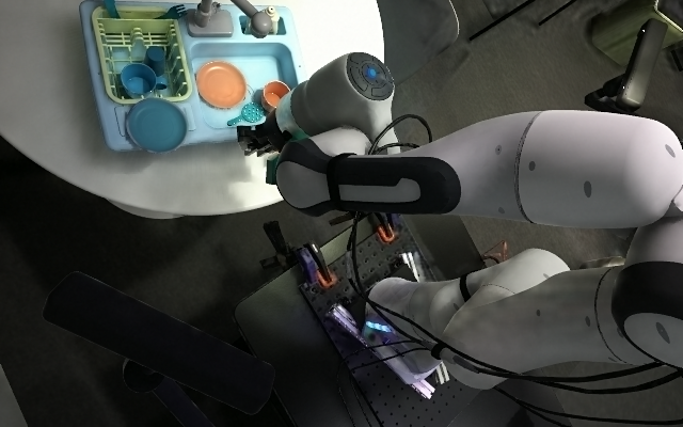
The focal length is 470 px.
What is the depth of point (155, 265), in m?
1.856
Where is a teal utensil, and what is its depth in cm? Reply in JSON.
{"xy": [253, 113], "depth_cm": 94.7}
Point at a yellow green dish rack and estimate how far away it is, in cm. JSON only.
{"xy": [143, 19], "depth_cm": 82.6}
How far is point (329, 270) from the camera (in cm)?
98.5
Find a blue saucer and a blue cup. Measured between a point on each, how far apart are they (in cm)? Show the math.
Blue saucer: pixel (146, 119), depth ~ 80.0 cm
Blue cup: pixel (146, 81), depth ~ 86.6 cm
Difference in the image plane ~ 8.7 cm
Depth difference = 86.6 - 80.0 = 6.6 cm
Distance = sqrt(difference in the image plane**2 + depth difference**2) = sqrt(8.7**2 + 6.6**2) = 10.9 cm
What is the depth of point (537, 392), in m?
1.202
